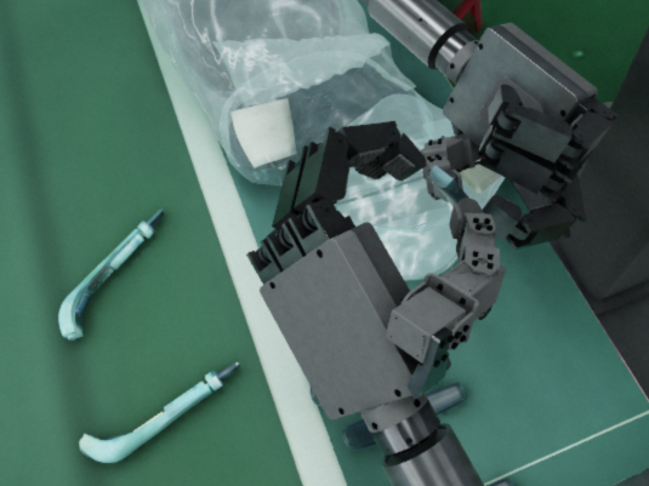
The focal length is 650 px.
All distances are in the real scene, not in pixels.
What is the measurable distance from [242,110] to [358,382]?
0.38 m

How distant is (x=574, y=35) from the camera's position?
1743 mm

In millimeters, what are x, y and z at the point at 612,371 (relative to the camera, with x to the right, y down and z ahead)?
(283, 126, 648)

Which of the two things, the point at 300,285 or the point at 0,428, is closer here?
the point at 300,285

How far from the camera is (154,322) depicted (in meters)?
0.73

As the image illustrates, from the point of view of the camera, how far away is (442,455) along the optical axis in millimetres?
390

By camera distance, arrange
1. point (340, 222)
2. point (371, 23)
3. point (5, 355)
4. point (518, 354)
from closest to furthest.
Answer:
point (340, 222)
point (518, 354)
point (5, 355)
point (371, 23)

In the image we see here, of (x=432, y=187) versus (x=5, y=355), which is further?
(x=5, y=355)

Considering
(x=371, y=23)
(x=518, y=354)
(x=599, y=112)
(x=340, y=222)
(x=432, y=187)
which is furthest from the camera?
(x=371, y=23)

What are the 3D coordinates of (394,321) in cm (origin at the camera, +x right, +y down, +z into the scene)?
(3.8, 4.3, 35.4)

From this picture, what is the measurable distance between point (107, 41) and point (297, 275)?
0.66 m

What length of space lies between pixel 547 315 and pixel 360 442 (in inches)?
9.17

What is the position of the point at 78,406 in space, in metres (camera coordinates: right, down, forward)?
(-0.268, 0.178, 0.706)

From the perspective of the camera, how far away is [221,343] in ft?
2.35

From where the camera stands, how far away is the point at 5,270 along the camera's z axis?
78.5 cm

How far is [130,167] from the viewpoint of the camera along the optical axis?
2.701 ft

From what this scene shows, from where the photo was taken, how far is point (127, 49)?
2.969 ft

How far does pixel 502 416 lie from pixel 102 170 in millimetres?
561

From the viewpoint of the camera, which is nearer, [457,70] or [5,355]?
[457,70]

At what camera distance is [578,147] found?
0.49m

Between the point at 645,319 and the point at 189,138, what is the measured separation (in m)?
0.74

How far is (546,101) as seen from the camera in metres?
0.53

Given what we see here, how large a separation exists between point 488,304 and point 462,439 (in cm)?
29.3
